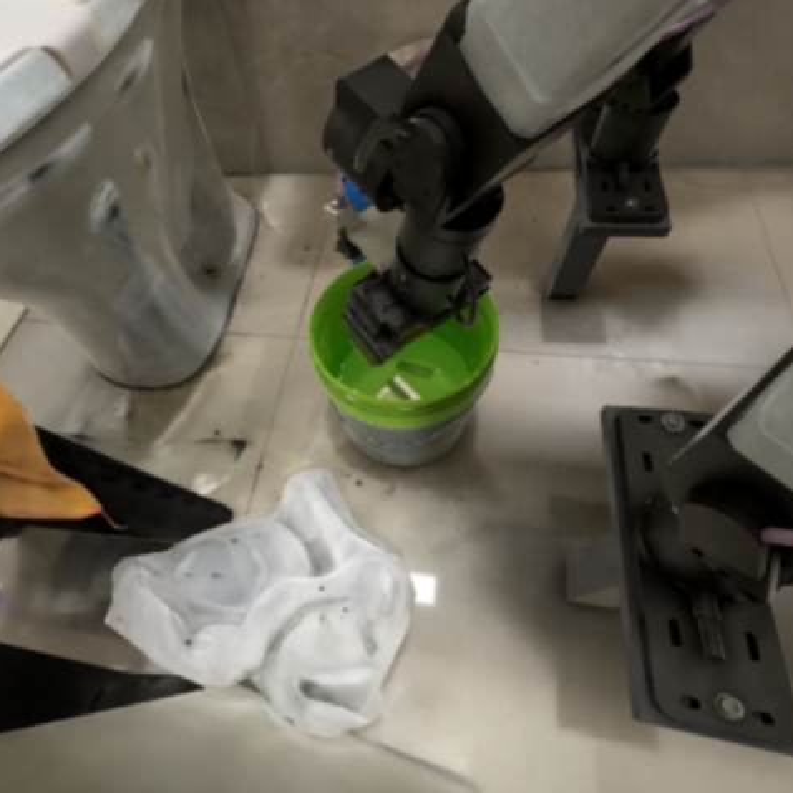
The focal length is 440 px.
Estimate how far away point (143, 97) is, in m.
0.43
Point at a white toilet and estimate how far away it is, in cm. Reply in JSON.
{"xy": [34, 229], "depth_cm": 35.7}
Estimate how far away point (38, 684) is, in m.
0.30
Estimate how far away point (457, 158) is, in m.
0.20
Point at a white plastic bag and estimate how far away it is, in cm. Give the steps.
Pixel: (314, 639)
Endpoints: (176, 674), (404, 564)
Size in the image = sqrt((404 - 176)^2 + (674 - 564)^2) = 253 px
True size ≈ 20.4 cm
Depth = focal length * true size / size in the image = 440 * 20.4 / 253 = 35.5 cm
